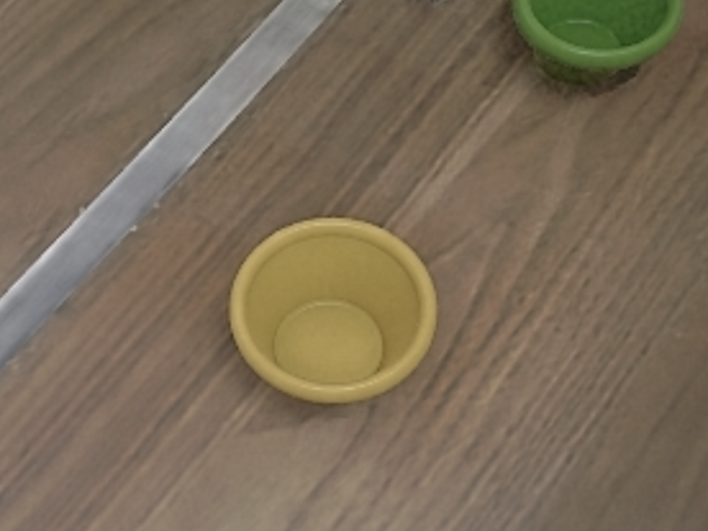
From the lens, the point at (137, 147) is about 13 inches away.
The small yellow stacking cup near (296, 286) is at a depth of 12 inches.
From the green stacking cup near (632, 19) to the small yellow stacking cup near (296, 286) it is 6 inches.
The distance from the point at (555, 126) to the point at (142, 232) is 5 inches.
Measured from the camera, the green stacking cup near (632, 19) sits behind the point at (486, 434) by 3 inches.
